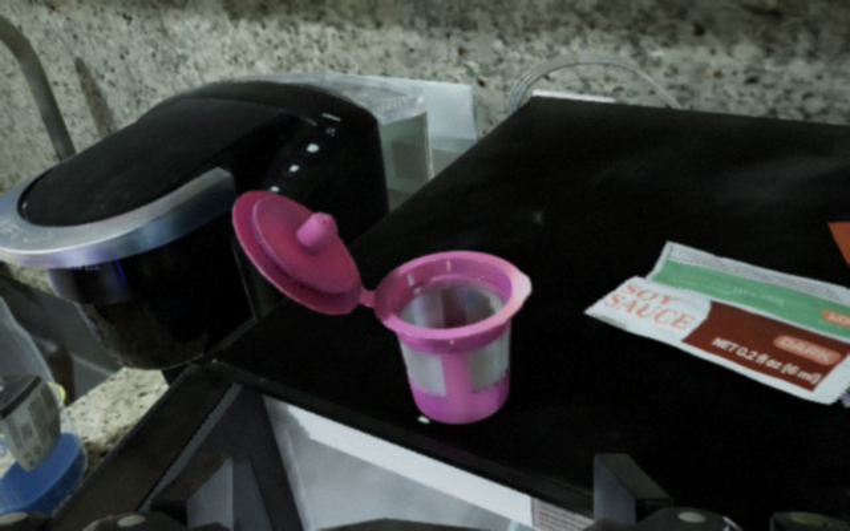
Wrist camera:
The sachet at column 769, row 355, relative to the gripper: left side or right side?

Right.

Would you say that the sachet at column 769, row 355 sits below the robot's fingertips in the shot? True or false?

False.

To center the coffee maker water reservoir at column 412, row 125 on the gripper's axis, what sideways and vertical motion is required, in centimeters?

Left: 0.7 cm / up: 13.5 cm.

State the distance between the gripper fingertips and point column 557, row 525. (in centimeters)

8.8 cm.

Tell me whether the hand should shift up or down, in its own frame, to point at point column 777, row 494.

Down.

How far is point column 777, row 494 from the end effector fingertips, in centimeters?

11.3 cm.

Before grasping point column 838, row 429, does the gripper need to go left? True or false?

False.

